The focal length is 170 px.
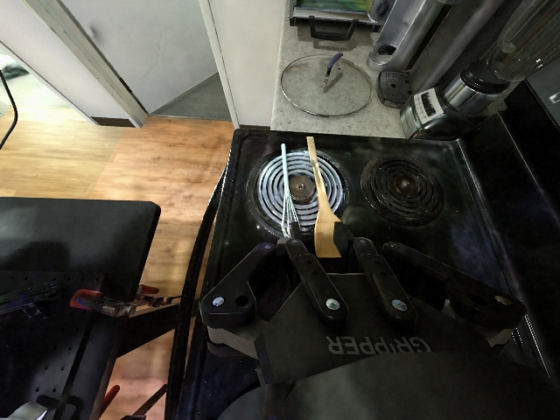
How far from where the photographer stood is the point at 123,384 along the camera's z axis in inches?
37.70

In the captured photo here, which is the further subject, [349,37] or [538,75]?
[349,37]

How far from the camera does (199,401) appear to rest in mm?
260

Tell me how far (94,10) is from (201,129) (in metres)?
0.85

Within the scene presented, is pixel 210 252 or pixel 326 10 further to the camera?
pixel 326 10

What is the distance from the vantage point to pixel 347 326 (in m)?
0.07

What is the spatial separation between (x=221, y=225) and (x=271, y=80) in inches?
48.14

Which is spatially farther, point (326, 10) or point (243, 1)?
point (243, 1)

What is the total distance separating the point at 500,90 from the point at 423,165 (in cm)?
20.3

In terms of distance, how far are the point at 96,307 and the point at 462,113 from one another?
33.49 inches

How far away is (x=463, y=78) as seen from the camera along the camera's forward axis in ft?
1.29

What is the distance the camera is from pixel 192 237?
1263mm

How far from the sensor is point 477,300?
75 mm

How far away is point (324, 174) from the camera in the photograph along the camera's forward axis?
1.295 ft

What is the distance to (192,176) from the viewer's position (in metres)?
1.45

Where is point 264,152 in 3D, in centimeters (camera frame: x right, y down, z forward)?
(-3.8, -14.3, 43.1)

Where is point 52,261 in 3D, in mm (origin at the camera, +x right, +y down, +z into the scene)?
(-447, 100, 339)
